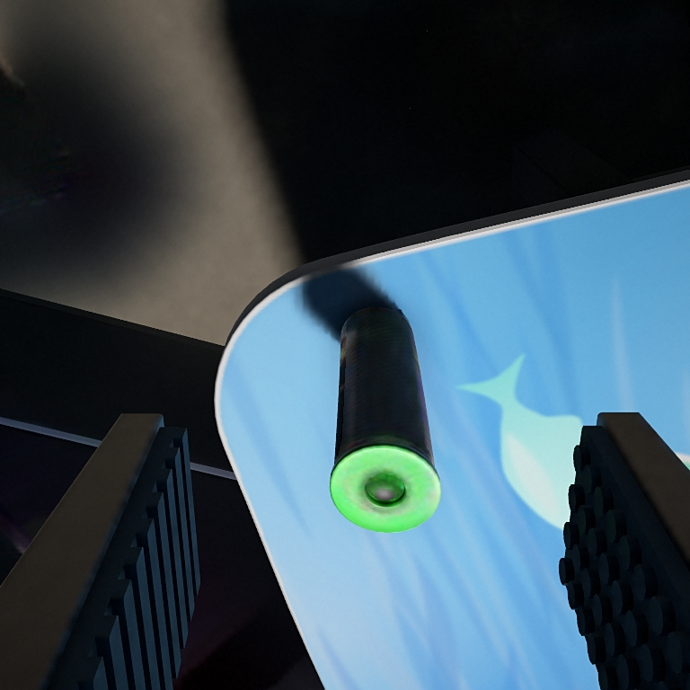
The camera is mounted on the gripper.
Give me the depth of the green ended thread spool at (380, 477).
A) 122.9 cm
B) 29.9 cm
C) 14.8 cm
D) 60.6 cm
C)
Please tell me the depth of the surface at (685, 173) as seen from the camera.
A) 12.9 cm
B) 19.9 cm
B)
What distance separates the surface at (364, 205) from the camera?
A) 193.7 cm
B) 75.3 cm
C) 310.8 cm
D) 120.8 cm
B)
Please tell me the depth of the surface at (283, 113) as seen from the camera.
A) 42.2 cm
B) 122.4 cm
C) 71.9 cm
C)
